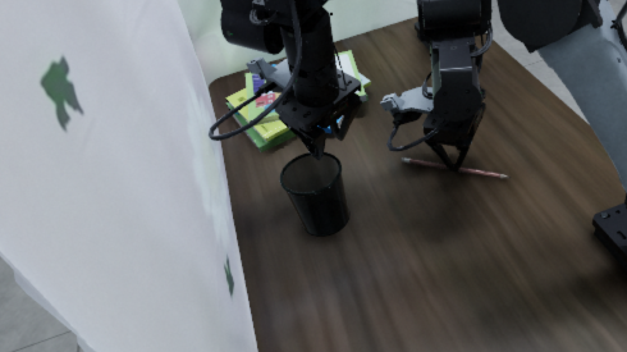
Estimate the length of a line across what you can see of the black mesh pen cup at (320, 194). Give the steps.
Physical span: about 12.4 cm
Endpoints: (301, 154), (338, 230)
Span in pixels = sqrt((338 - 301)^2 + (230 - 154)^2) = 85 px
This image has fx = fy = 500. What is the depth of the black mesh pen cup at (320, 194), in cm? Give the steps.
Depth = focal length * physical span / span in pixels = 500 * 12.4 / 85 = 72.9 cm
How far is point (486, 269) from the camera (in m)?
0.661
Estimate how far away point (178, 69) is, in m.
0.468
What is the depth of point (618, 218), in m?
0.648
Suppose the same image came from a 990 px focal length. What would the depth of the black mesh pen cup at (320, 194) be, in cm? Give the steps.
Depth = focal length * physical span / span in pixels = 990 * 12.4 / 85 = 144.4 cm
